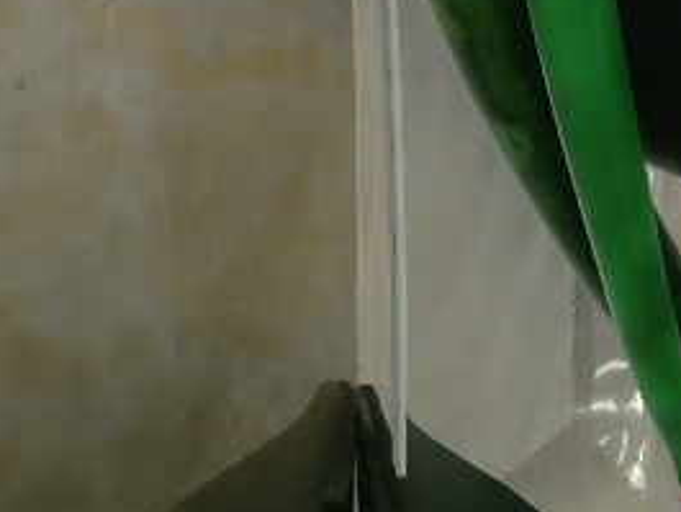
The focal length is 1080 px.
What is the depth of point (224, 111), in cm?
25.1
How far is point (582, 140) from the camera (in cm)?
24.0
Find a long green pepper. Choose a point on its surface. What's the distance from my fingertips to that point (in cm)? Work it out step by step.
Where the fingertips would meet: at (358, 458), depth ≈ 19.3 cm
Long green pepper: at (561, 3), depth ≈ 21.9 cm
Ahead = object depth − fingertip depth = 21.9 − 19.3 = 2.6 cm
Right of the fingertips ≈ 4.1 cm
Down from the fingertips ≈ -8.5 cm
Distance = √(ahead² + right² + down²) = √(2.6² + 4.1² + (-8.5)²) = 9.8 cm
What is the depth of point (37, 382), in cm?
22.1
